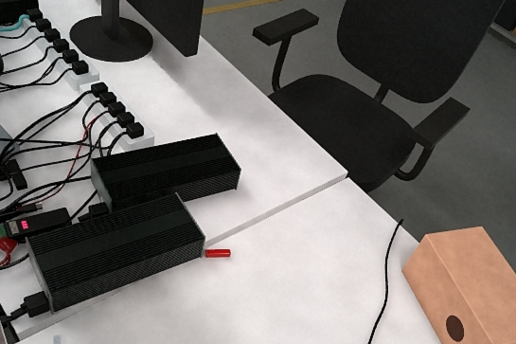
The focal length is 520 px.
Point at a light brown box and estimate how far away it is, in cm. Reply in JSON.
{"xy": [477, 306], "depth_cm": 83.9}
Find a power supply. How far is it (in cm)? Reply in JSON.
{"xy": [135, 255], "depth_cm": 82.6}
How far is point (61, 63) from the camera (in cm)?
115.4
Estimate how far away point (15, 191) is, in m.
0.93
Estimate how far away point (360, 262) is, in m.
1.00
